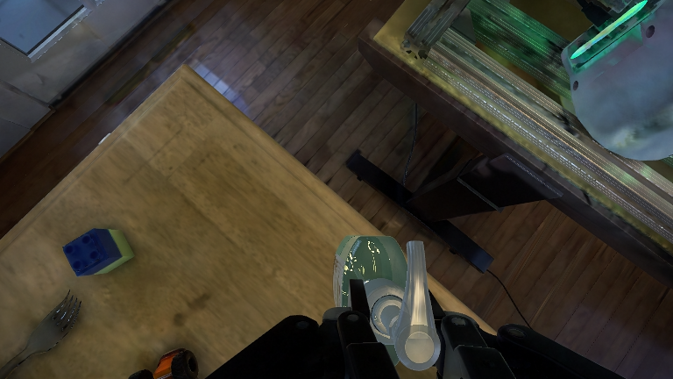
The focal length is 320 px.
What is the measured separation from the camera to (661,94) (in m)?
0.280

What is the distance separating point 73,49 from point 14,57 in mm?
184

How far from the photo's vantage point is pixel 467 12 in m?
0.391

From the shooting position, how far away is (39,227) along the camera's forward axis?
329mm

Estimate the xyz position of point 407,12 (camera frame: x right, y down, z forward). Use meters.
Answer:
(0.097, -0.241, 0.432)

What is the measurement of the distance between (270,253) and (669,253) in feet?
1.560

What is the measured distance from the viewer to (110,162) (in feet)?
1.120

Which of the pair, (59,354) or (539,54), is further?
(539,54)

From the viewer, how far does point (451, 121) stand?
1.462 feet

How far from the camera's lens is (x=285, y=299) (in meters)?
0.321

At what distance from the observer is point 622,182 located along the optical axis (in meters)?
0.353

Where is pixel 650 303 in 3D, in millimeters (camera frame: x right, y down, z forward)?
(1190, 430, 1198)

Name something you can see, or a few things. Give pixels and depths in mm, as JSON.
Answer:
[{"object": "fork", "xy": [51, 328], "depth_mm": 311}]

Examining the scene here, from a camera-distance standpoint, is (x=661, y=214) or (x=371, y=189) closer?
(x=661, y=214)

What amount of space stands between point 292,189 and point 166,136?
0.497 feet

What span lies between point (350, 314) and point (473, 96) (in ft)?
1.196

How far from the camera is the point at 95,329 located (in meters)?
0.314

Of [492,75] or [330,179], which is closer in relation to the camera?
[492,75]
